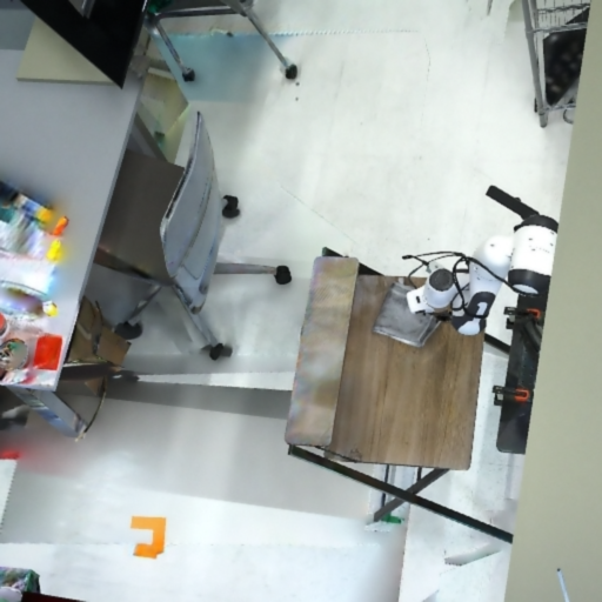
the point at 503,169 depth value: 5.2m
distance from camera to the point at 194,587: 4.7m
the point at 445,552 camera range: 4.6m
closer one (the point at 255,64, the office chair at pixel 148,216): the office chair at pixel 148,216
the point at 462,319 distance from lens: 3.7m
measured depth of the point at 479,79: 5.4m
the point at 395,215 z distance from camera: 5.2m
